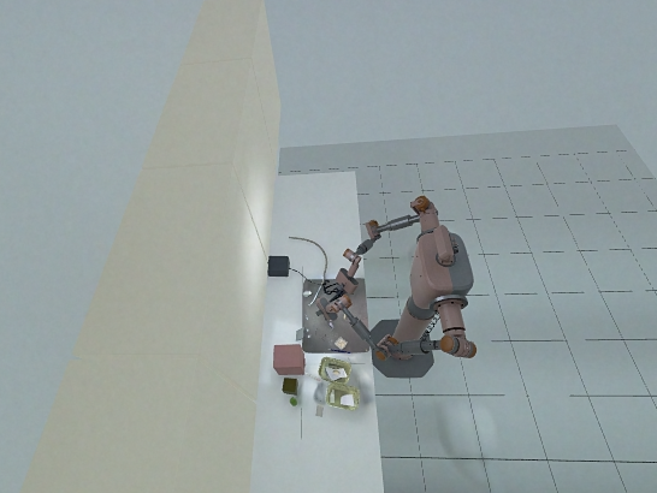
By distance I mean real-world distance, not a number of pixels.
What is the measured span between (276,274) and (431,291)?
40.92 inches

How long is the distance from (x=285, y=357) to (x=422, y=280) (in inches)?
31.94

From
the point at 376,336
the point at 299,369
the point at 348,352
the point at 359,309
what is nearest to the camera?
the point at 299,369

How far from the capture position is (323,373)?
6.091 ft

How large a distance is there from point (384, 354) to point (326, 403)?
40.3 cm

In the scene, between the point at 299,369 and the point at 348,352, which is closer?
the point at 299,369

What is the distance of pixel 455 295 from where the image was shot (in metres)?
1.508

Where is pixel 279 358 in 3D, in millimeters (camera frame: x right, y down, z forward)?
(-262, 607, 1741)

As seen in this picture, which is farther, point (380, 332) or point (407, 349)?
point (380, 332)

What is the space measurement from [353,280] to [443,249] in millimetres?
640

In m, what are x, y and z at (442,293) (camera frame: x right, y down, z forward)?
(0.507, 0.219, 1.537)

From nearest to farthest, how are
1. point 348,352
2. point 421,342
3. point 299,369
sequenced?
point 421,342
point 299,369
point 348,352

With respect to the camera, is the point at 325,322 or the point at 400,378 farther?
the point at 400,378

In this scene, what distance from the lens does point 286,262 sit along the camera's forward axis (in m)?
2.180

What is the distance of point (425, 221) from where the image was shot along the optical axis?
180.0 centimetres

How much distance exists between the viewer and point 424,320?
1988 millimetres

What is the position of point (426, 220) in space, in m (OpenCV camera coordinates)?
(0.506, -0.128, 1.798)

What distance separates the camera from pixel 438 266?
5.160 ft

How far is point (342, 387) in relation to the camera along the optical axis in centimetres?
179.5

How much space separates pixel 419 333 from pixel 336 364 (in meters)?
0.628

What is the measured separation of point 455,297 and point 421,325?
0.607 m

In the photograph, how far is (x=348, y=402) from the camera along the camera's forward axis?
1767mm

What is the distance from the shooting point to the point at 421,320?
6.529ft
